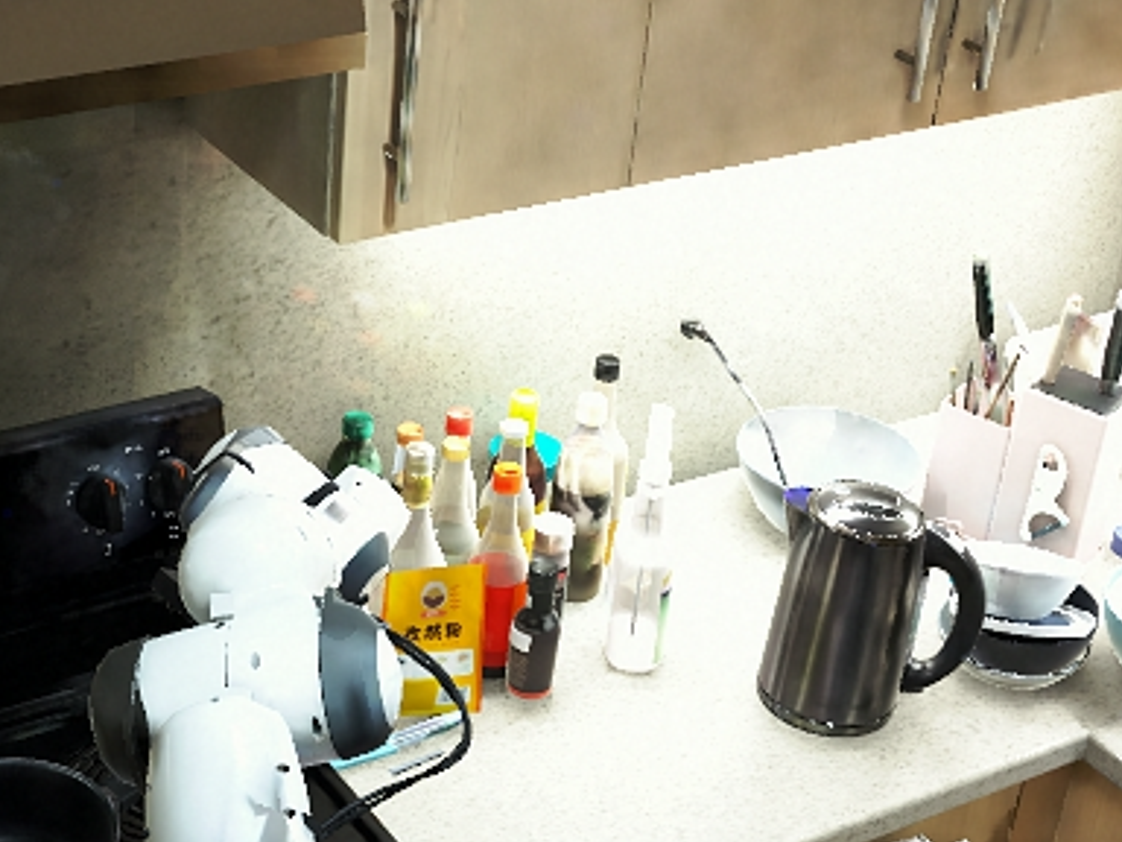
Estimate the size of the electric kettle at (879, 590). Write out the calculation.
Real size ≈ 24.9 cm
Endpoints: (860, 724), (894, 488)
Apparent size = √((894 − 860)² + (724 − 488)²) = 238 px
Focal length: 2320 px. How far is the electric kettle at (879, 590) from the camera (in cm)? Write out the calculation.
Depth = focal length × real size / apparent size = 2320 × 24.9 / 238 = 242.7 cm
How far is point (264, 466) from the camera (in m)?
1.96
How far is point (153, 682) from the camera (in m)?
1.57
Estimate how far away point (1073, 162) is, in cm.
295.0
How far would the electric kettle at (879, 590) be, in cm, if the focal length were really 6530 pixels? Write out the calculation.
Depth = focal length × real size / apparent size = 6530 × 24.9 / 238 = 683.2 cm
